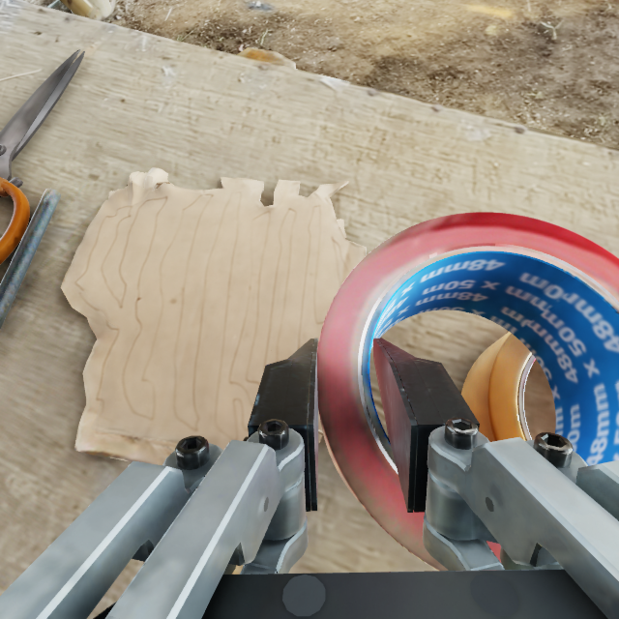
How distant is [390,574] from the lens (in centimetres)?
4.5

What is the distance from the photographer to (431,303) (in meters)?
0.158

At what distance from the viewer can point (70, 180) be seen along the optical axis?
27.5cm

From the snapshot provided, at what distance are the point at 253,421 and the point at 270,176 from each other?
0.723 feet

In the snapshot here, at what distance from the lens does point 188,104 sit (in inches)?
11.64

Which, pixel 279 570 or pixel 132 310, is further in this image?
pixel 132 310

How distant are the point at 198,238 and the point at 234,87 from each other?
0.130 m

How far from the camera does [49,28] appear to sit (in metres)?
0.332

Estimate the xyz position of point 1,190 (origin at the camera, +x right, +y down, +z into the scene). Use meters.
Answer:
(-0.197, -0.076, 0.263)

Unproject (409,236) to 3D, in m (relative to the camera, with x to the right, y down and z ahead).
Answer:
(0.030, -0.022, 0.125)

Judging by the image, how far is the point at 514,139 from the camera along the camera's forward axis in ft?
0.895

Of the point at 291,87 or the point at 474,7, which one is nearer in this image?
the point at 291,87

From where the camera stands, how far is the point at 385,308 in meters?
0.117

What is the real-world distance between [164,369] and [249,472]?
18.2 cm

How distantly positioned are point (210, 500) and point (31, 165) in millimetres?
317

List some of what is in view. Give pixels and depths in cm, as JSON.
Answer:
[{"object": "dark grey rod", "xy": [24, 261], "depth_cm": 24.5}, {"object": "orange-handled scissors", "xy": [28, 127], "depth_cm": 28.6}]

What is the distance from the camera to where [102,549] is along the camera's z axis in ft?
0.140

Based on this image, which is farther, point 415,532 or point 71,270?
point 71,270
